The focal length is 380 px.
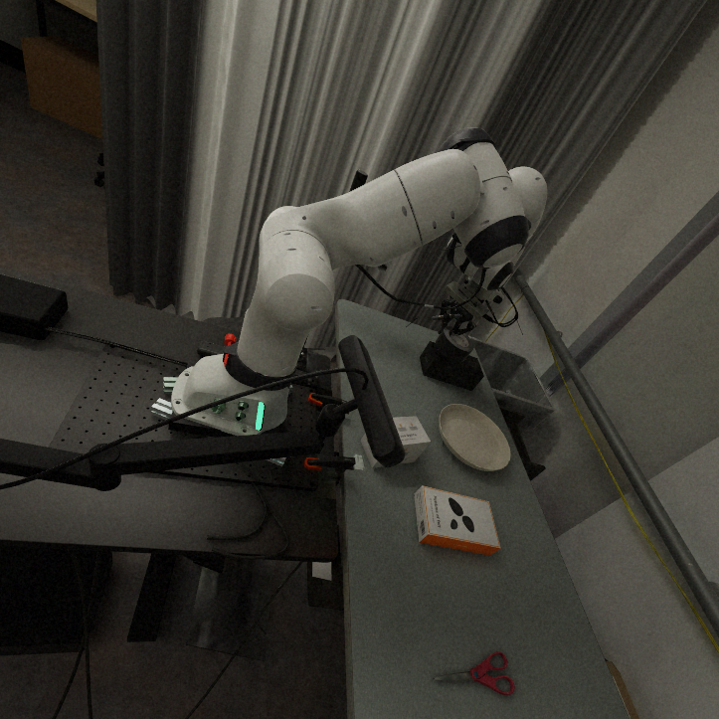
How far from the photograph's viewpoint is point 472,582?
0.757m

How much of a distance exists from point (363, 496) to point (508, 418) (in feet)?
2.743

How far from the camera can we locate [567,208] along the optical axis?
1.996m

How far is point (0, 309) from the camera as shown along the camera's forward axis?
79.4 centimetres

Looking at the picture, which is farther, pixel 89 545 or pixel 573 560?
pixel 573 560

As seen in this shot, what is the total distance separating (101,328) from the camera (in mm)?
917

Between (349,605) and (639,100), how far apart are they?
2287 mm

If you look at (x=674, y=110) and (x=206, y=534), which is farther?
(x=674, y=110)

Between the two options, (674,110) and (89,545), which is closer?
(89,545)

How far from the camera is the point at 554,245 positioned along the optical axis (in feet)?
6.509

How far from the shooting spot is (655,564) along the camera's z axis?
933 millimetres

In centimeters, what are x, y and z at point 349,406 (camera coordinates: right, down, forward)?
(-0.8, 5.9, 44.3)

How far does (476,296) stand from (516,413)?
545 millimetres

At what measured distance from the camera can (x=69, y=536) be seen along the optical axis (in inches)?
22.66

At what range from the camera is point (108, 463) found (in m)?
0.354

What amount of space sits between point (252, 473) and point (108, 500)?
0.231 metres

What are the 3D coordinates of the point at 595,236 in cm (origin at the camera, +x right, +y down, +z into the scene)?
(104.9, -52.0, 171.3)
